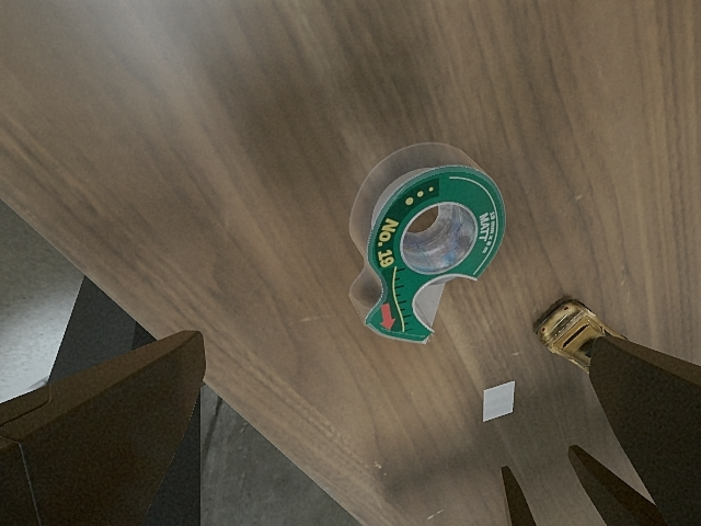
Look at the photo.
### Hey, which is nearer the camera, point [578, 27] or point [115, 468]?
point [115, 468]

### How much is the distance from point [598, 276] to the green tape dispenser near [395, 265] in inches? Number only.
5.1

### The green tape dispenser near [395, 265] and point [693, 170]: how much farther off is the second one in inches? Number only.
1.7

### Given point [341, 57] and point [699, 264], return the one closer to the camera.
point [341, 57]

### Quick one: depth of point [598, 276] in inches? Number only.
9.8

